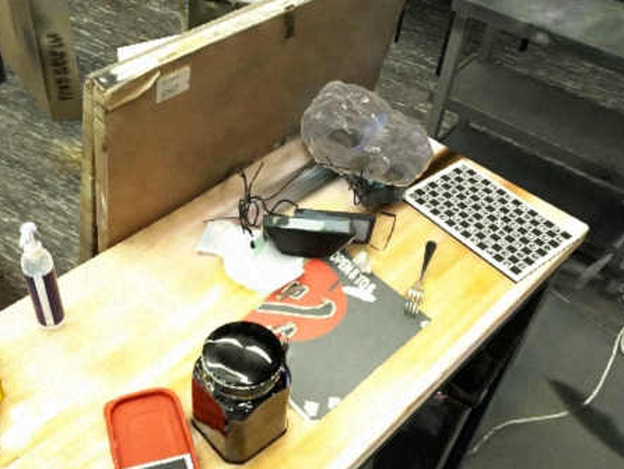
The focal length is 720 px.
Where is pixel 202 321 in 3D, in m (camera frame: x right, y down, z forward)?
(-0.186, 0.147, 1.200)

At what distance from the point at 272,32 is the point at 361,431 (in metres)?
0.694

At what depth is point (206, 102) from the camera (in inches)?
49.44

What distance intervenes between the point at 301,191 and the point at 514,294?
18.01 inches

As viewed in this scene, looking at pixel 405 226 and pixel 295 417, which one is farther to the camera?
pixel 405 226

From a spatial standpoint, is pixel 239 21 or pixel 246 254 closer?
pixel 239 21

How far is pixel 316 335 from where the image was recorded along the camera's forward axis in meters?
1.197

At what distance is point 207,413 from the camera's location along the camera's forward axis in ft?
3.235

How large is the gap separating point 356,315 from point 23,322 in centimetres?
56.1

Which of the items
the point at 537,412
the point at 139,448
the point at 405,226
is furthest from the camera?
the point at 537,412

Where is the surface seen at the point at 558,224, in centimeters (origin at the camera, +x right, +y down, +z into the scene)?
(48.3, -1.8, 145.6)

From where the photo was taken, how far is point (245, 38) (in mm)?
1225

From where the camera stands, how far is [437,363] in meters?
1.186

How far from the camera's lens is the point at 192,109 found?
1.237 meters

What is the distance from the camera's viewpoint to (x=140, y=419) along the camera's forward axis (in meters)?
1.050

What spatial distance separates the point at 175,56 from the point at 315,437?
619 millimetres

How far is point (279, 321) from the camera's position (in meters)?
1.208

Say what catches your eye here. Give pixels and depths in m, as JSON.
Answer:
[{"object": "dark jar", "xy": [224, 410], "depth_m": 0.933}, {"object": "large cardboard box", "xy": [259, 87], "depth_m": 1.358}]
